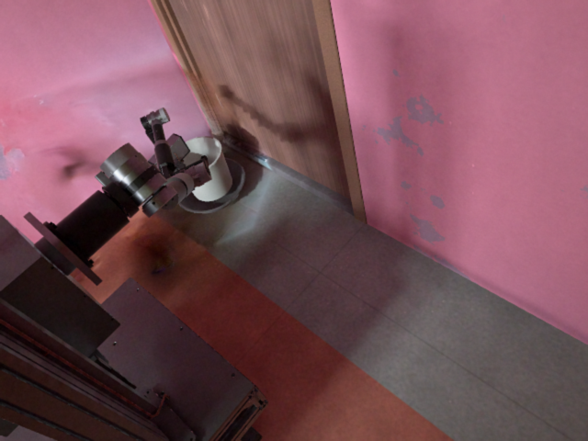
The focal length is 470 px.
- Check if point [378, 199] is closer to camera than point [15, 253].
[1] Yes [2] No
- 2
- Say the depth of point [156, 271].
[1] 73.7 in [2] 41.0 in
- 1
- Point [416, 64] — depth?
[1] 14.8 in [2] 41.9 in [3] 29.6 in [4] 21.0 in
- 2
- Looking at this photo, would you say point [215, 368] is nearer to the camera than point [111, 178]?
[1] No [2] Yes
- 1
